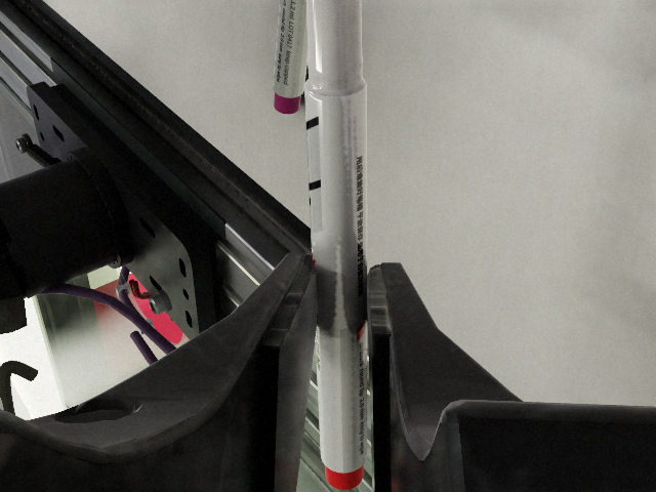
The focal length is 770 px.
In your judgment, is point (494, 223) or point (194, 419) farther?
point (494, 223)

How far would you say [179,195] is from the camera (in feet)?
1.291

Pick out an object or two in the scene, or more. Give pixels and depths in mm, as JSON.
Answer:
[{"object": "white pen", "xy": [336, 224], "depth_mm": 135}]

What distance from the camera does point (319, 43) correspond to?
0.386 feet

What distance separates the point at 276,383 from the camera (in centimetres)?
10.7

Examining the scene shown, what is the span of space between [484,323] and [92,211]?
0.805 ft

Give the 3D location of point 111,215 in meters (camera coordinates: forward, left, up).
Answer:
(0.408, 0.114, 0.016)

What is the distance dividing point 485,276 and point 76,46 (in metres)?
0.365

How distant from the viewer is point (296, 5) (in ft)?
0.772

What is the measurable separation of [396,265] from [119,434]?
3.43 inches

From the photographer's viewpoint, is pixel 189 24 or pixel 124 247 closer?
pixel 189 24

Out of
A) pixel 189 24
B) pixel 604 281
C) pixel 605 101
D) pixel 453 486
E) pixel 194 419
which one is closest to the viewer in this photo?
pixel 453 486

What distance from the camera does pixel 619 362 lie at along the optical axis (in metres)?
0.197

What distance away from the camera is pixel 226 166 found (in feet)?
1.291

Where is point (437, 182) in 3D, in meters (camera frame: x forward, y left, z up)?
(0.228, -0.032, 0.019)

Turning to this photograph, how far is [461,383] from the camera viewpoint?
9.0cm

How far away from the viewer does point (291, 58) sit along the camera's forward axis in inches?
9.79

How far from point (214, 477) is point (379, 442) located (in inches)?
1.32
